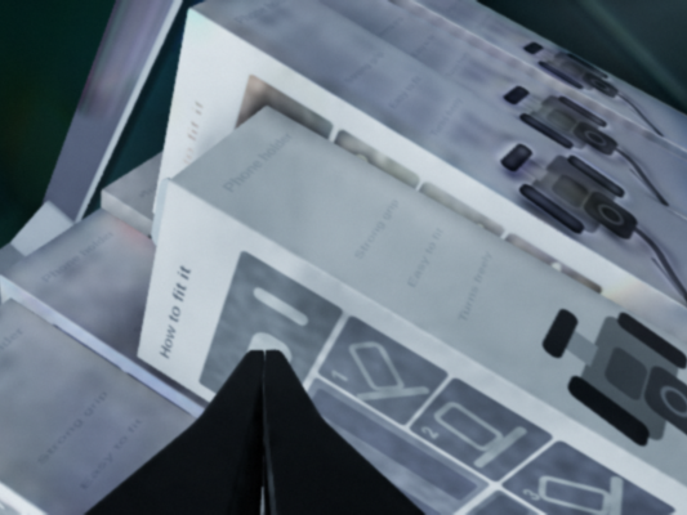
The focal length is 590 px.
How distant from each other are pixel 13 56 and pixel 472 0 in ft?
0.92

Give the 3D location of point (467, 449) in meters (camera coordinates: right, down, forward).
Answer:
(0.026, 0.041, 0.126)

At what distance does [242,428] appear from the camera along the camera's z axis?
0.08 m

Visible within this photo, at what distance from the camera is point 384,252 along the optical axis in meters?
0.12

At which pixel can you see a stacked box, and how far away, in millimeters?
[651,249], 146 millimeters

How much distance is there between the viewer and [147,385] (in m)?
0.17

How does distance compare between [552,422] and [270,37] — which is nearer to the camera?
[552,422]

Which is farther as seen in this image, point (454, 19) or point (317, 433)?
point (454, 19)

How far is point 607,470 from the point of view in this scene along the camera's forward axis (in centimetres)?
11.3

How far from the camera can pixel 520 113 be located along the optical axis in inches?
6.87

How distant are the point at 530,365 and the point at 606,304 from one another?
3.4 centimetres

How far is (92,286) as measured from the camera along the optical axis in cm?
17.3

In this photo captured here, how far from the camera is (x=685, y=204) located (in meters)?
0.17

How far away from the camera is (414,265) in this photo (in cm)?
12.4

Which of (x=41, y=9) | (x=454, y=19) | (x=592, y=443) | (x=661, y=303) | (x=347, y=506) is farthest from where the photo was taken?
(x=41, y=9)

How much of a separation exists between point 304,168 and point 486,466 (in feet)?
0.25

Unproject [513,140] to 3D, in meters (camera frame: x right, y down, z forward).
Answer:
(0.044, -0.030, 0.156)
